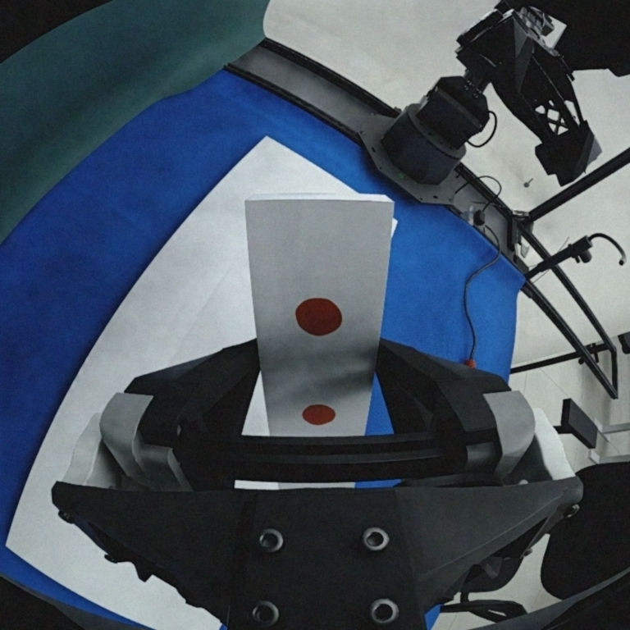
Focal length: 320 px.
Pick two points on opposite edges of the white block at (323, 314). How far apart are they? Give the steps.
Actual span ≈ 5.4 cm
Edges: (254, 314), (382, 314)
Apparent span = 382 − 254 = 128 px
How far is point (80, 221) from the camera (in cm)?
27.5
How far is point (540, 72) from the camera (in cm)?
14.9
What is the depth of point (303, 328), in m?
0.136
